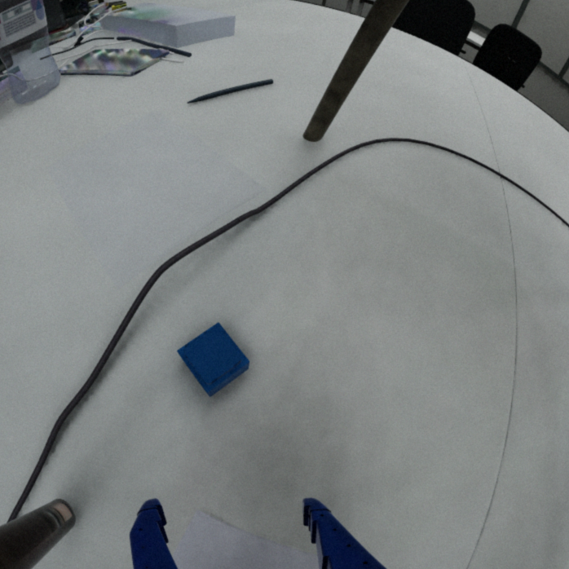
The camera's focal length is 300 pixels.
Input: Please tell me the depth of the pen @ <266, 81> as seen from the camera. Use centimeters. No need to be exact. Digits only.
Output: 38
Input: Determine whether the water bottle @ <37, 70> or the black cable @ <124, 324> is closer to the camera.
Output: black cable
Input: Which sits in front relative to the camera, the spot at pixel <190, 306> or the blue block @ <204, 353>?
Output: blue block @ <204, 353>
Input: Pick the nearer of the spot at pixel <377, 119> and the spot at pixel <149, 154>.
Output: spot at pixel <149, 154>
Input: I want to know how far the pen @ <266, 81> is from the water bottle @ <37, 70>. Use centimeters. No need to be exact. Digits only.
Output: 40
Input: Give me the depth of the spot at pixel <378, 209>. Use centimeters. No need to be exact. Digits only.
Output: 28
